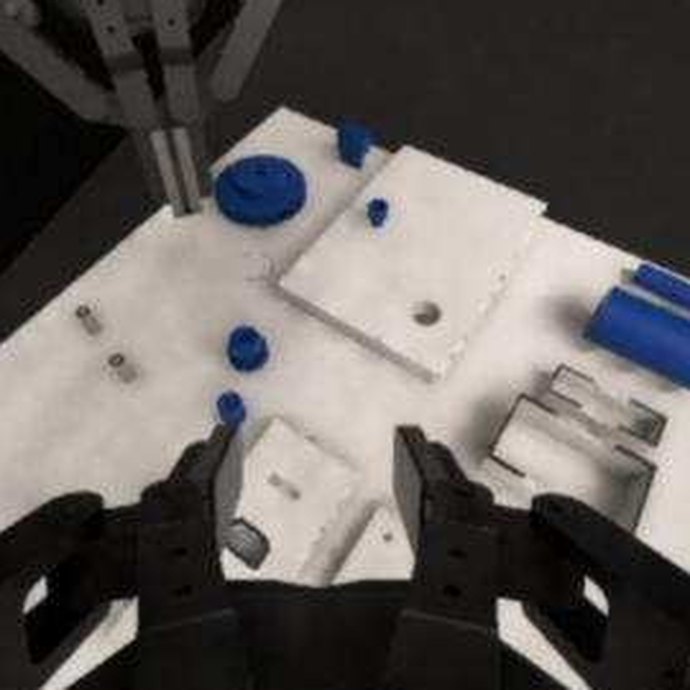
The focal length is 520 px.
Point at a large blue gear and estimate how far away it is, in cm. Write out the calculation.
Pixel: (259, 190)
Edge pixels: (215, 191), (306, 191)
Size in pixels = 306 - 215 = 91 px
True size ≈ 6.1 cm
Distance from the camera = focal length * true size / size in pixels = 520 * 6.1 / 91 = 34.9 cm
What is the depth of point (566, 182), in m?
0.375
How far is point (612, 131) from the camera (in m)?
0.405
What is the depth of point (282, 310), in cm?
30.9
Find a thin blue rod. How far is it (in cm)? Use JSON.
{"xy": [650, 274], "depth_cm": 30.4}
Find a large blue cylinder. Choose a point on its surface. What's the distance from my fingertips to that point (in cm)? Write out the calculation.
Where the fingertips would meet: at (317, 463), depth ≈ 15.1 cm
Large blue cylinder: at (681, 343), depth ≈ 25.9 cm
Forward = object depth - fingertip depth = 25.9 - 15.1 = 10.8 cm
Right of the fingertips ≈ 17.9 cm
Down from the fingertips ≈ -3.2 cm
Distance = sqrt(forward^2 + right^2 + down^2) = sqrt(10.8^2 + 17.9^2 + (-3.2)^2) = 21.1 cm
